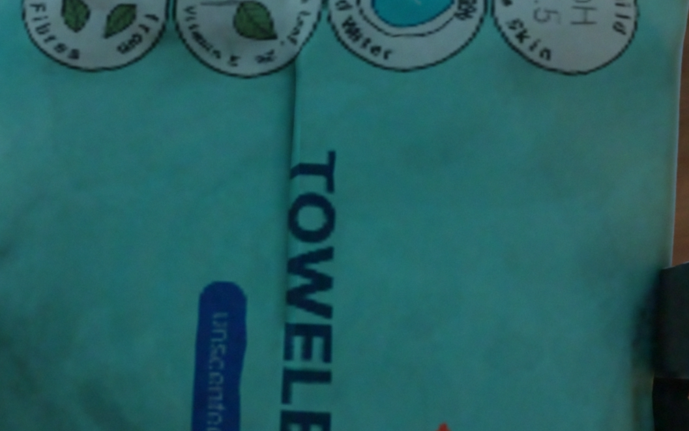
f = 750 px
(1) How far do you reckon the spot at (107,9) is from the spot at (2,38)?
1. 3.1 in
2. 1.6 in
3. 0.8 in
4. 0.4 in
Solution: 4
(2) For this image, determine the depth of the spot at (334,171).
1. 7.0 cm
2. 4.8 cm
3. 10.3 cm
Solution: 1
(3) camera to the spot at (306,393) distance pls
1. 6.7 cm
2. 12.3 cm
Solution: 1
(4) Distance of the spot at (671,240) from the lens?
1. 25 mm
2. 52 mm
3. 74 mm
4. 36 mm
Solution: 3
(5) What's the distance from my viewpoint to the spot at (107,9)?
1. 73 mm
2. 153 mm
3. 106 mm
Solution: 1
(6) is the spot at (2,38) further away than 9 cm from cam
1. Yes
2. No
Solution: 2
